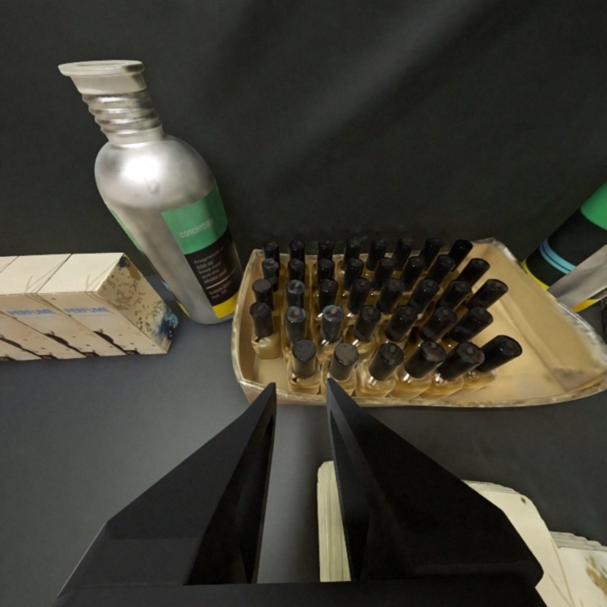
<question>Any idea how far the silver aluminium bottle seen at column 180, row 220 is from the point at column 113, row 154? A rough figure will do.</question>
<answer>4 cm.</answer>
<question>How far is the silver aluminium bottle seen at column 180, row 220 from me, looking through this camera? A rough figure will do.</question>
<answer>14 cm.</answer>
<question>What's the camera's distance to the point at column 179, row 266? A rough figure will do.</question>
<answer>16 cm.</answer>
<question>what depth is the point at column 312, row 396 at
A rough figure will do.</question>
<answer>15 cm.</answer>
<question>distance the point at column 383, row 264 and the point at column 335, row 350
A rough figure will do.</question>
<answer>9 cm.</answer>
